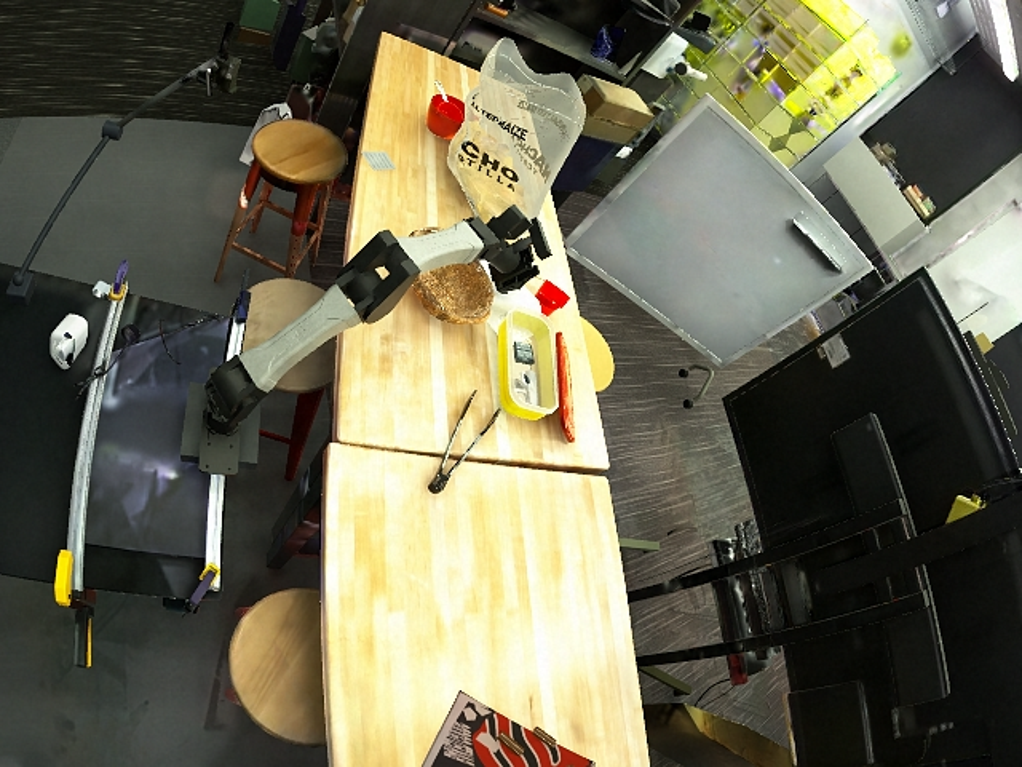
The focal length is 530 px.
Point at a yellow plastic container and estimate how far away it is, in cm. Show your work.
Position in the image: (529, 325)
Opposite edges: (498, 362), (557, 362)
Apparent size = 557 − 498 = 59 px
Physical size ≈ 12.7 cm
Distance = focal length × physical size ÷ apparent size = 530 × 12.7 ÷ 59 = 114.1 cm
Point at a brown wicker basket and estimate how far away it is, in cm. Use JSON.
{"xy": [454, 293], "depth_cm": 107.9}
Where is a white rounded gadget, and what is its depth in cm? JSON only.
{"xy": [75, 339], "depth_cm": 73.5}
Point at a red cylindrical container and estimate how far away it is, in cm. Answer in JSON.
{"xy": [436, 123], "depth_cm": 133.7}
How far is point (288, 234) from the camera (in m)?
2.131
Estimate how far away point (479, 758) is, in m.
0.686
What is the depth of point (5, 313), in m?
0.710
